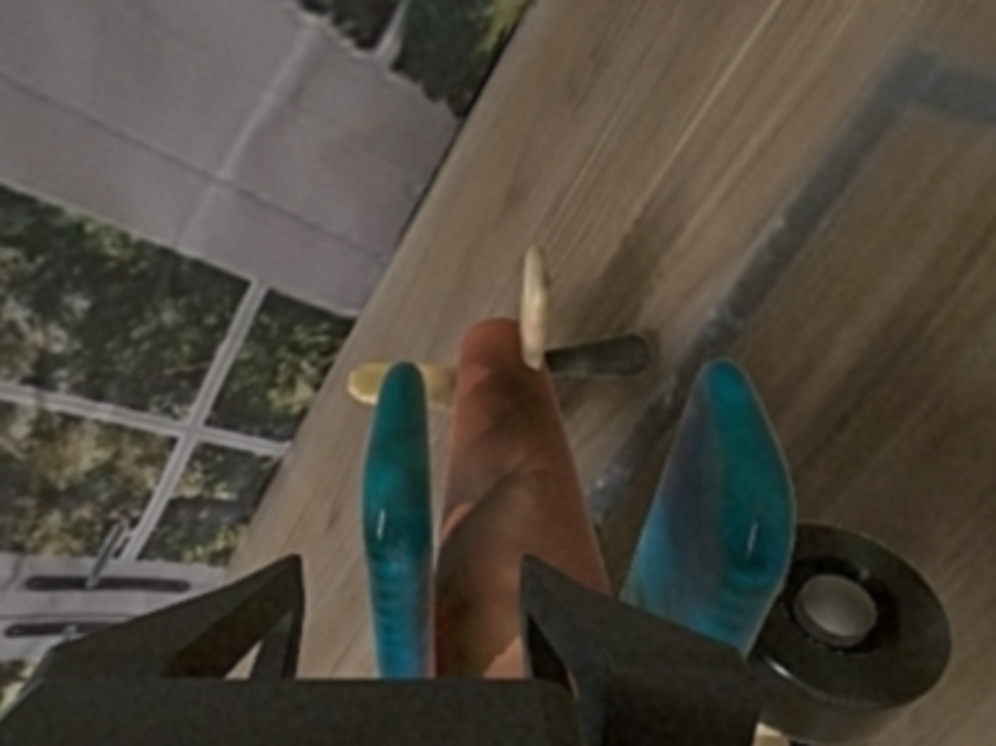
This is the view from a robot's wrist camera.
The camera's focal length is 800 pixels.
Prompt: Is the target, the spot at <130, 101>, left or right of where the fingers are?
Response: left

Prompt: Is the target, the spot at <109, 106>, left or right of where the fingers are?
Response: left

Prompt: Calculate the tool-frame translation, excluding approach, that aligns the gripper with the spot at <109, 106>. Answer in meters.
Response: 0.169 to the left, 0.091 up

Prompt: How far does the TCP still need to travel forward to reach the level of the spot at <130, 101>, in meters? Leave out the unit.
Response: 0.321

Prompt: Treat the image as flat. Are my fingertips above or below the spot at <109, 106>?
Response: below

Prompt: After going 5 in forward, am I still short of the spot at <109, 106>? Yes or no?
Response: yes

